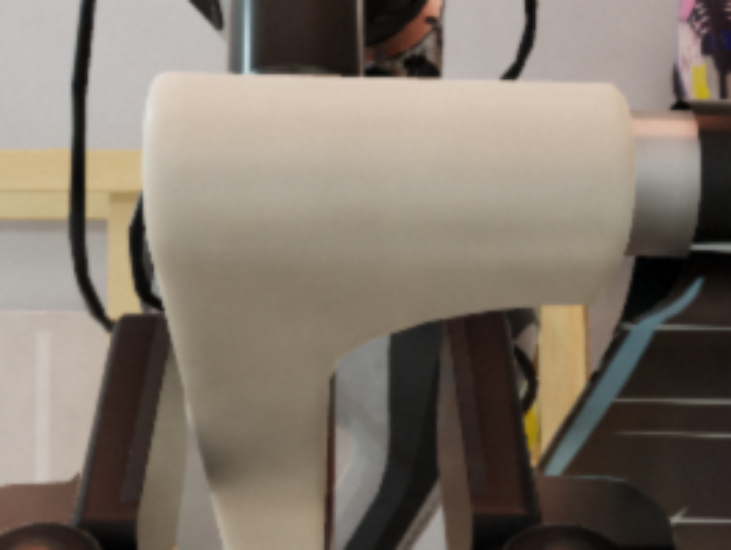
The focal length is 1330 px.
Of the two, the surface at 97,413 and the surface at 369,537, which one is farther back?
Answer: The surface at 369,537 is further.
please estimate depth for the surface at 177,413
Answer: It's 5.9 inches away.
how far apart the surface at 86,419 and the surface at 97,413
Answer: Close to 54.9 inches.
